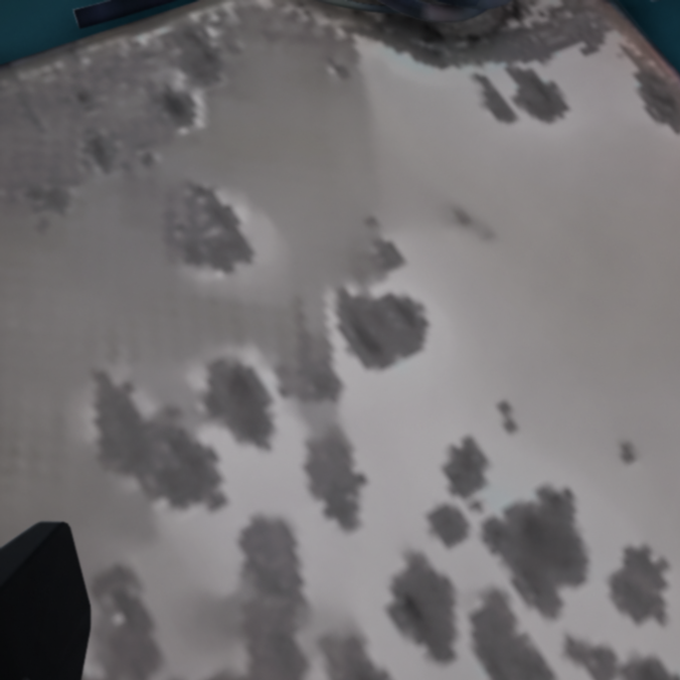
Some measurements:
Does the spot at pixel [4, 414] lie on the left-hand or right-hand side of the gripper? left
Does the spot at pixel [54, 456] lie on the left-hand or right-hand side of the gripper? left
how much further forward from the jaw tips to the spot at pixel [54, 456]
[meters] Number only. 0.063
